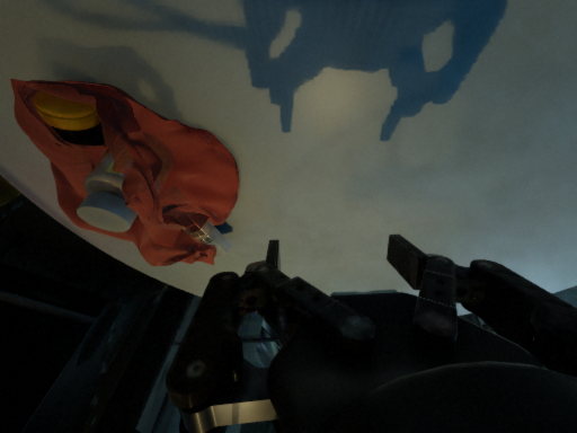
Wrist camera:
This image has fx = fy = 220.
what depth is the orange plastic bag at 185,180 at
Use centimeters. 22.6 cm
Give me the depth of the spot at 96,239. Use centimeters. 44.4 cm
As seen in the photo, which lies farther from the camera: the spot at 424,63 or the spot at 471,214? the spot at 471,214
How far is the spot at 499,319 from me, looking through this camera (centimeters)? 9.9 cm
The spot at 354,162 and the spot at 408,106: which is further from the camera? the spot at 354,162
Based on this photo, what's the distance between the orange plastic bag at 185,180 and the spot at 354,162 (centimeters)? 17.8 cm
From where this photo was taken, how far away is the spot at 550,126 (centimeters)? 18.0 cm
